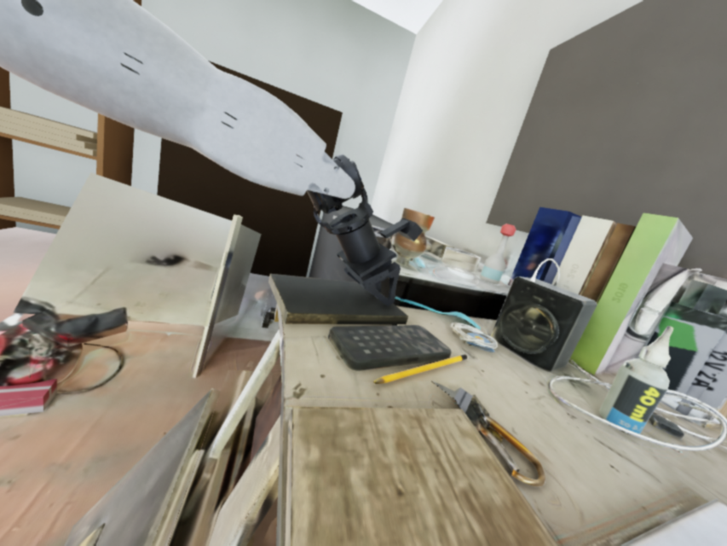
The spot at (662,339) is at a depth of 30.5 cm.
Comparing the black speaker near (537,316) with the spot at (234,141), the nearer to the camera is the spot at (234,141).
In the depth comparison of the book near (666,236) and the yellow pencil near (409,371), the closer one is the yellow pencil.
